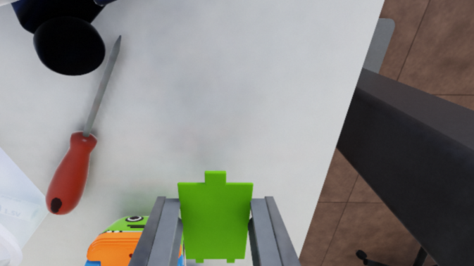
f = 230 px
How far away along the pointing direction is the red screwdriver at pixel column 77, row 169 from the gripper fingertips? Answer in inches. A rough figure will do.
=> Roughly 2 inches
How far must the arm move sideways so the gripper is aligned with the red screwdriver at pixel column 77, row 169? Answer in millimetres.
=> Left 98 millimetres
